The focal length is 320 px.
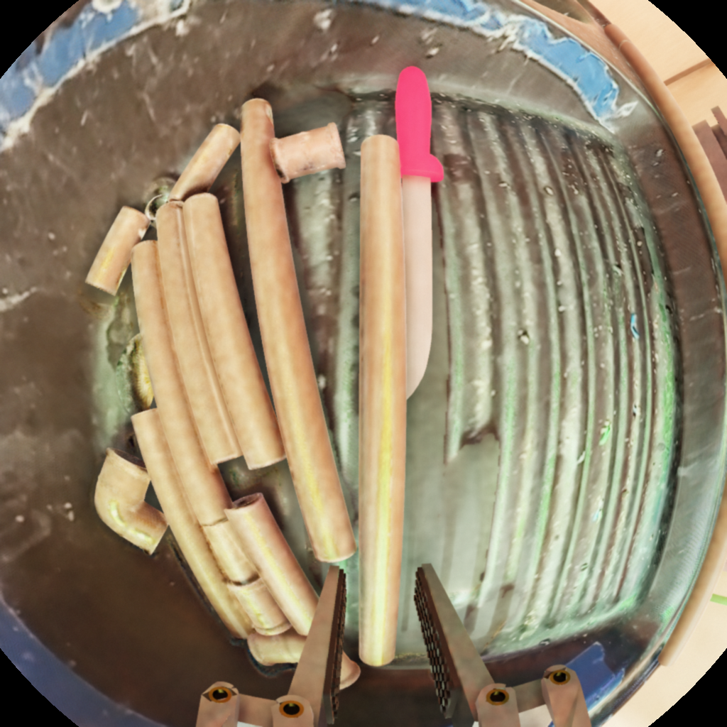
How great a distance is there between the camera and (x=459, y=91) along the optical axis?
0.505ft

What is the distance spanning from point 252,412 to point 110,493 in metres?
0.089

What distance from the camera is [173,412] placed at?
0.123 metres

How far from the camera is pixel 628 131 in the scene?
143mm

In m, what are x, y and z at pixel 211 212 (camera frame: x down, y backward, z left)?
(-0.074, -0.132, 0.074)

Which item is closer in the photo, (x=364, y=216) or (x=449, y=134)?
(x=364, y=216)

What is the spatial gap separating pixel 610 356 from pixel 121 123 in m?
0.289

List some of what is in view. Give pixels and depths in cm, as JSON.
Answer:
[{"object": "brown elbow fitting", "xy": [146, 528], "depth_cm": 11.5}, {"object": "long brown pipe", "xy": [373, 458], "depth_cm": 12.1}, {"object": "short brown pipe stub", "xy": [118, 250], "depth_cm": 12.2}]

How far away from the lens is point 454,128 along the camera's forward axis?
0.152m

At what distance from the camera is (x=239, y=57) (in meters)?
0.109

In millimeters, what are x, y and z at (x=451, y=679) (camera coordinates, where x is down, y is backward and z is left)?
(89, -56, -25)

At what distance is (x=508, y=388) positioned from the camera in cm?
13.8

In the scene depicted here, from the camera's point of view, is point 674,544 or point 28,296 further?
point 674,544

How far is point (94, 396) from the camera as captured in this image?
133 mm

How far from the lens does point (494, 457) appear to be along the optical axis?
137 millimetres

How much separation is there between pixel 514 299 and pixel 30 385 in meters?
0.243

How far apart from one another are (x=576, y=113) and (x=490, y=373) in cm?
22.4
